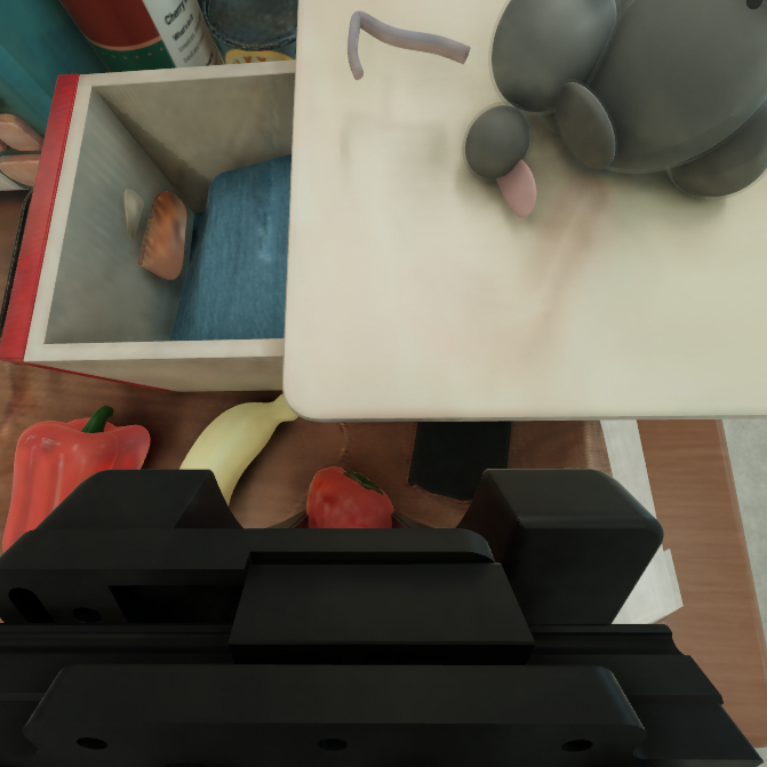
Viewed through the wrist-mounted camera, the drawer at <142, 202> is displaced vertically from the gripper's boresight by 134 millimetres up.
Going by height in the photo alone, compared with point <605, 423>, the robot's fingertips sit lower.
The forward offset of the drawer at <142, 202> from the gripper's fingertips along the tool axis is 57 millimetres.
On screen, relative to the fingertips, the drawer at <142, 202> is higher.
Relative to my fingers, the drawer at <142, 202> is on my left.
